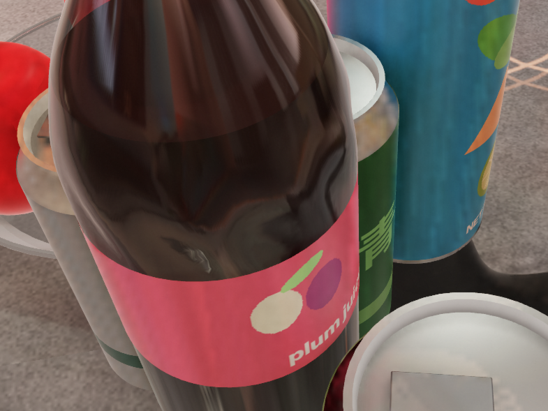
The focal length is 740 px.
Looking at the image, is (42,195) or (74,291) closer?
(42,195)

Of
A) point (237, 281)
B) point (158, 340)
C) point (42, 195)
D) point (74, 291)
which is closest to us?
point (237, 281)

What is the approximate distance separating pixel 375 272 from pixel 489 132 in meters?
0.073

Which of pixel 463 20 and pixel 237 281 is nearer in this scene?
pixel 237 281

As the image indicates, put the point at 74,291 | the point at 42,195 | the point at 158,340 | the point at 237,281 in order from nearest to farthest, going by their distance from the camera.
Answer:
the point at 237,281, the point at 158,340, the point at 42,195, the point at 74,291

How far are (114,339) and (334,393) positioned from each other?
119mm

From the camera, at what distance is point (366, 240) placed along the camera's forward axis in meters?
0.245

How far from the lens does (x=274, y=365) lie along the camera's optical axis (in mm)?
173

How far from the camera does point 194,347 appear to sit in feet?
0.544

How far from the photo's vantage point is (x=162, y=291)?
0.497 ft

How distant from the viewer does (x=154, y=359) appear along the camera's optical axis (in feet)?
0.591

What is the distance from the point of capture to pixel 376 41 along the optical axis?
246mm

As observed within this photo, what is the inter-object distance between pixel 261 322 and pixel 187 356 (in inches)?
0.86

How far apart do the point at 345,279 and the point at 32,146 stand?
0.350 ft

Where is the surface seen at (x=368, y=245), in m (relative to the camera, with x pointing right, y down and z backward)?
(0.032, 0.014, -0.248)

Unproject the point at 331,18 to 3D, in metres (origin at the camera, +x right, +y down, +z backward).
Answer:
(0.020, -0.065, -0.262)

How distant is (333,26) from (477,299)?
12.7 centimetres

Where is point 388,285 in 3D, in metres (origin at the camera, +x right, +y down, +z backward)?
(0.044, 0.030, -0.282)

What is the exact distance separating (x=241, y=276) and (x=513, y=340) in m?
0.067

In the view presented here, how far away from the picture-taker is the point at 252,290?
5.93 inches

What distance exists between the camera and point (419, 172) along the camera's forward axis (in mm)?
283

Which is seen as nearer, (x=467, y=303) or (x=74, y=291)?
(x=467, y=303)

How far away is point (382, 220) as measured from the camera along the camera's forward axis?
24.7 cm
